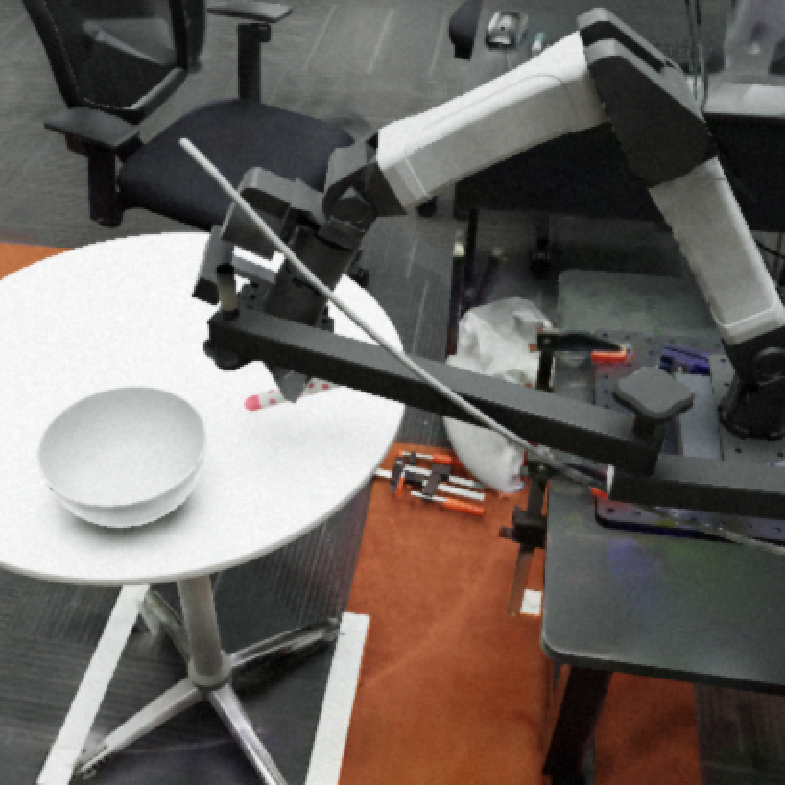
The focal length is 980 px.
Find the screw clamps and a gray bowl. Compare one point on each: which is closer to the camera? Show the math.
Screw clamps: at (413, 478), depth: about 198.4 cm
Gray bowl: at (135, 469), depth: about 104.5 cm
Depths: 104.5 < 198.4
Closer to the camera: gray bowl
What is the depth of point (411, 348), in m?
2.33
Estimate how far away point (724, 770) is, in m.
1.54
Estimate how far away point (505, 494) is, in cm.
198.4
